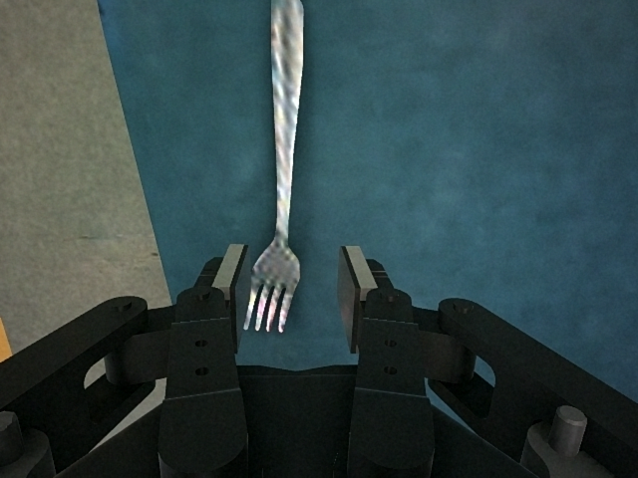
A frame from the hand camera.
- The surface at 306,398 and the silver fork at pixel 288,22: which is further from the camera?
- the silver fork at pixel 288,22
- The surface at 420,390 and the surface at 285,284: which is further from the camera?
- the surface at 285,284
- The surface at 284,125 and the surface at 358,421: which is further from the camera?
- the surface at 284,125
